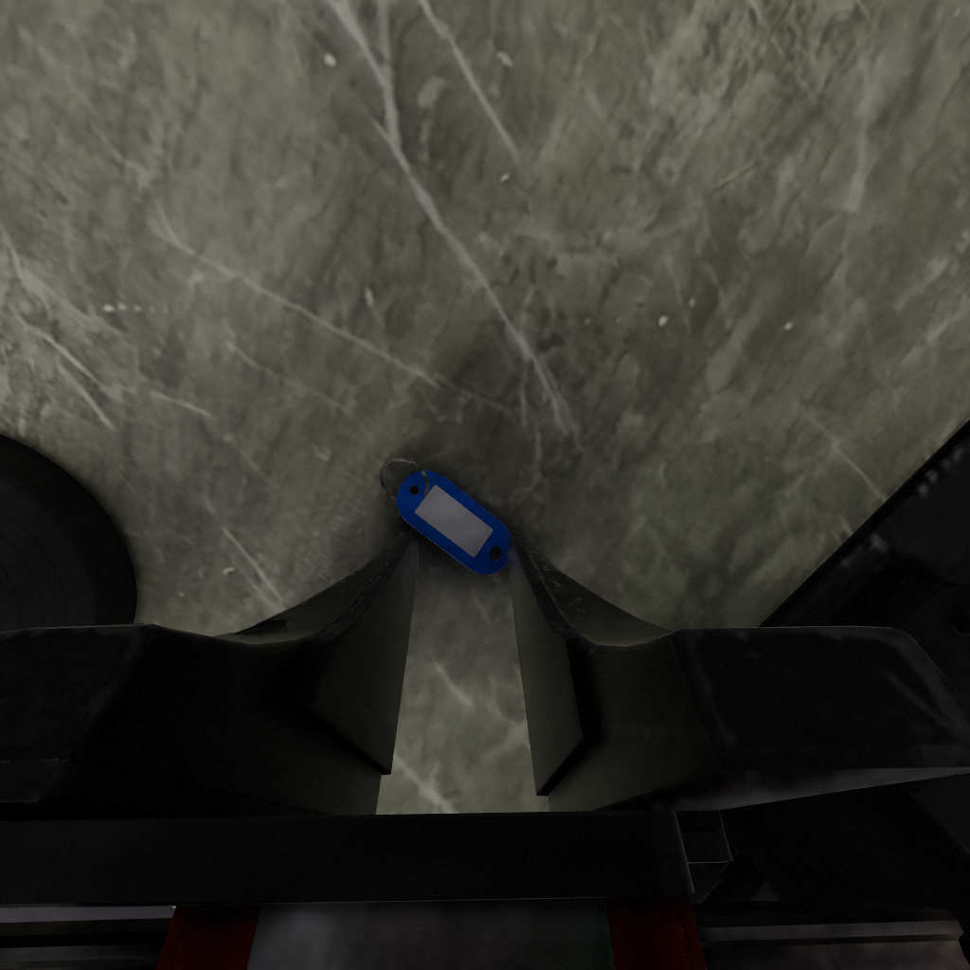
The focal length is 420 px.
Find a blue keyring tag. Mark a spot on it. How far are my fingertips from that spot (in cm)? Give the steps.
Where the fingertips would meet: pixel (461, 531), depth ≈ 14.3 cm
Blue keyring tag: pixel (457, 519), depth ≈ 15.4 cm
Ahead = object depth - fingertip depth = 15.4 - 14.3 = 1.1 cm
Right of the fingertips ≈ -0.2 cm
Down from the fingertips ≈ -0.3 cm
Total distance = sqrt(ahead^2 + right^2 + down^2) = sqrt(1.1^2 + (-0.2)^2 + (-0.3)^2) = 1.2 cm
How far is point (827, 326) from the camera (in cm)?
14.7
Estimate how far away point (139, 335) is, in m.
0.139
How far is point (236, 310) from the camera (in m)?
0.138
